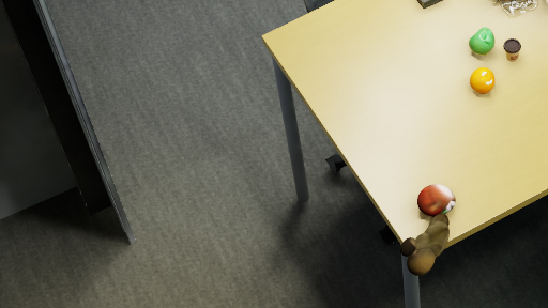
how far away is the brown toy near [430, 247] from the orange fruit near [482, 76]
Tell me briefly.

Roughly 59 centimetres in a straight line.

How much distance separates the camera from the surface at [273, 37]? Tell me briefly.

Close to 439 centimetres.

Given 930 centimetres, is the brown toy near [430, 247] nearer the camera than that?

yes

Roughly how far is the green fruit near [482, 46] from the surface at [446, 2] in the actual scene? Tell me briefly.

About 25 centimetres, straight-line.

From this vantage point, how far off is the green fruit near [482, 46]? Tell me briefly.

421 centimetres or so.

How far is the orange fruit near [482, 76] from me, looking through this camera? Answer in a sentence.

I'd estimate 415 centimetres.

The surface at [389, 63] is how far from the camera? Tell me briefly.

About 429 centimetres from the camera.

